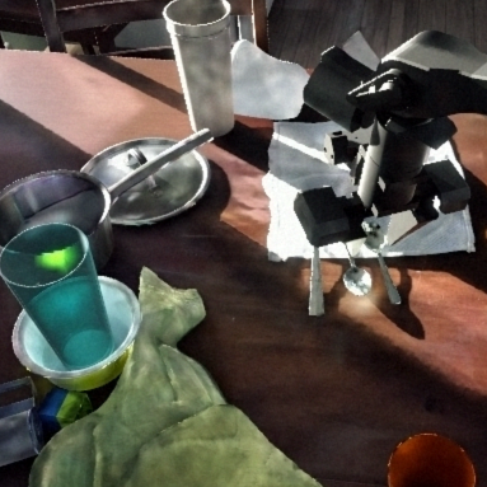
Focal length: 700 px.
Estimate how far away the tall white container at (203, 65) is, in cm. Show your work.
Real size ≈ 7.6 cm
Edges: (178, 66), (231, 65)
Size in the image = √((231 - 178)² + (66 - 65)²) = 53 px
Distance = focal length × real size / size in the image = 700 × 7.6 / 53 = 100.4 cm
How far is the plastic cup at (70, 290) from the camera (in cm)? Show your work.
Real size ≈ 7.7 cm
Edges: (30, 317), (96, 273)
Size in the image = √((96 - 30)² + (317 - 273)²) = 79 px
Distance = focal length × real size / size in the image = 700 × 7.7 / 79 = 68.2 cm
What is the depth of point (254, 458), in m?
0.670
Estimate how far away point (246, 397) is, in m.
0.773
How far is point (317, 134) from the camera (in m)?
1.105
